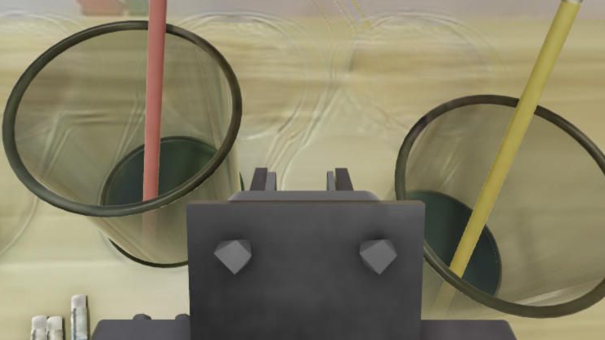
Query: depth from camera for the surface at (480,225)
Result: 0.203 m
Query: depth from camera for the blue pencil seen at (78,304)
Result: 0.224 m
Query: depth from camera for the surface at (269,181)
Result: 0.141 m
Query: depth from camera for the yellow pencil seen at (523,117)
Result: 0.179 m
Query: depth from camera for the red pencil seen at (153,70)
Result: 0.189 m
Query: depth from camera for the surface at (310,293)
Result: 0.050 m
